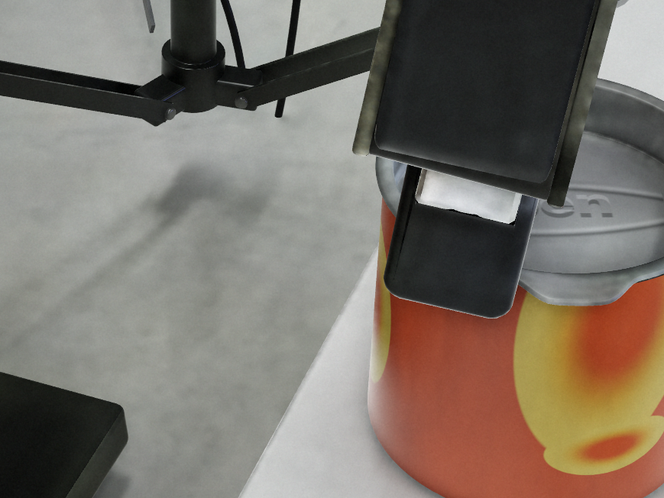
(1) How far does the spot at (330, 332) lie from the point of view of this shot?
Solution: In this image, the depth of the spot at (330, 332) is roughly 538 mm.
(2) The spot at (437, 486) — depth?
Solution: Judging by eye, the spot at (437, 486) is 500 mm from the camera.
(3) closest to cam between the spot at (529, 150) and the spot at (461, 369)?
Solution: Measured from the camera, the closer of the spot at (529, 150) and the spot at (461, 369) is the spot at (529, 150).
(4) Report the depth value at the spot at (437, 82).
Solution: The spot at (437, 82) lies at roughly 393 mm from the camera.
